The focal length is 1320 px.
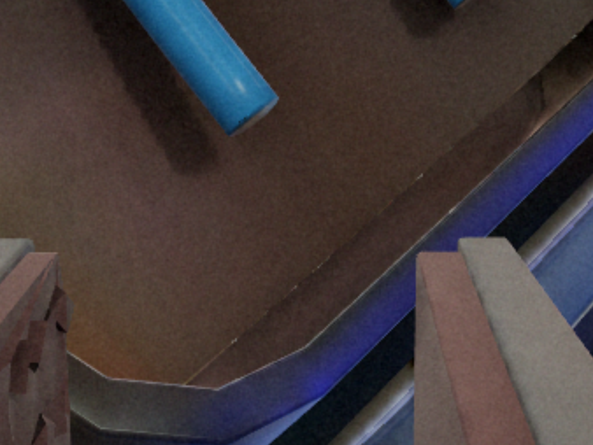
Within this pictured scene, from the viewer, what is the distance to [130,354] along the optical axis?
0.562 feet

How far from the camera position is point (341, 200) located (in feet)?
0.68

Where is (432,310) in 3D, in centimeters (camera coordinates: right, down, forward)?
(0.8, 0.5, 7.8)

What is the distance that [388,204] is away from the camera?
8.38 inches

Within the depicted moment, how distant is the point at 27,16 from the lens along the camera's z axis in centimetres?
18.1

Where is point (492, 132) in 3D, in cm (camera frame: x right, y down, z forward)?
(3.5, -1.6, 23.6)

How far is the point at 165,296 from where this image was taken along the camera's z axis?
18.1 centimetres

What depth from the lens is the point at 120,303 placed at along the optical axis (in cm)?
17.3

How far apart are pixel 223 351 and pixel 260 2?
0.06 metres

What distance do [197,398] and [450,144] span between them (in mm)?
100

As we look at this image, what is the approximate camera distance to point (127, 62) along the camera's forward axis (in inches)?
7.49

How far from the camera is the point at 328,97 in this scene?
0.687 feet

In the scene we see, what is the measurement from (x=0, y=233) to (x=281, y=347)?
0.05 metres

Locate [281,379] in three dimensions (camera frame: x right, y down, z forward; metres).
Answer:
(-0.002, 0.016, 0.132)

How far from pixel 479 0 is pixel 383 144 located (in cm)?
3.1

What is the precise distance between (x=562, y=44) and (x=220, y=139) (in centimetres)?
6.5

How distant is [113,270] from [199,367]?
18mm

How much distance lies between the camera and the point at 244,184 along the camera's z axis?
0.648ft
